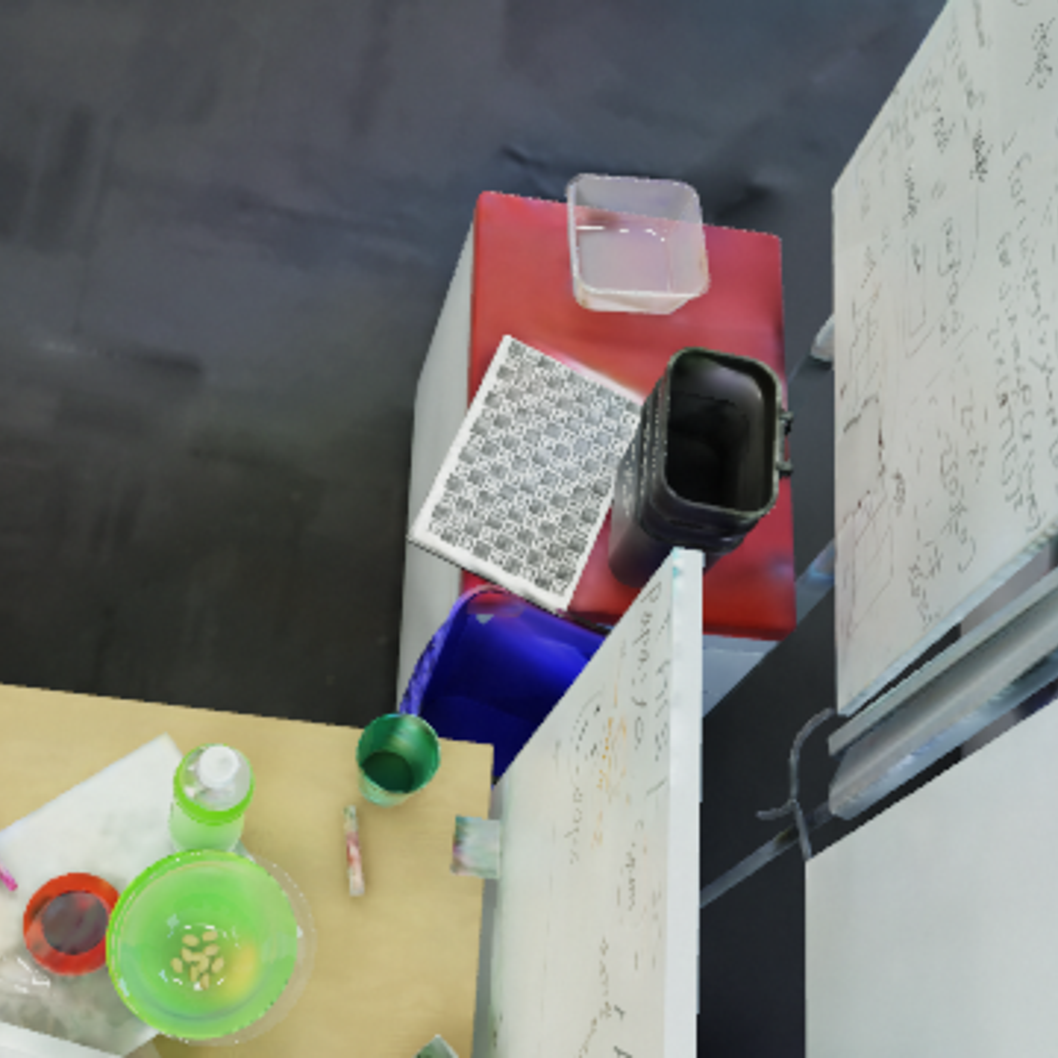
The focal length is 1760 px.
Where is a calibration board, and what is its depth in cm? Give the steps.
Position in the image: (553, 483)
Opposite edges: (455, 437), (605, 511)
Size in pixels = √((605 - 455)² + (511 - 437)²) = 167 px
Real size ≈ 19.3 cm
Depth = focal length × real size / size in pixels = 1760 × 19.3 / 167 = 203.4 cm
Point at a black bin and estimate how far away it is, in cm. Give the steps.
Position in the image: (715, 433)
Opposite edges: (718, 528), (730, 352)
Size in pixels = √((730 - 718)² + (528 - 352)²) = 176 px
Real size ≈ 19.5 cm
Depth = focal length × real size / size in pixels = 1760 × 19.5 / 176 = 195.0 cm
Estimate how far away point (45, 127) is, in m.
2.73
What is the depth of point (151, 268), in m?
2.67
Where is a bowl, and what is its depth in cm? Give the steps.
Position in the image: (280, 936)
Opposite edges: (109, 947), (316, 947)
Size in pixels = 316 - 109 = 207 px
Real size ≈ 17.1 cm
Depth = focal length × real size / size in pixels = 1760 × 17.1 / 207 = 145.4 cm
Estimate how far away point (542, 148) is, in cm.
293.4
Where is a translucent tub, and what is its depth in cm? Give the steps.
Position in the image: (624, 248)
Opposite edges: (570, 243), (704, 243)
Size in pixels = 704 - 570 = 134 px
Real size ≈ 16.9 cm
Depth = focal length × real size / size in pixels = 1760 × 16.9 / 134 = 222.0 cm
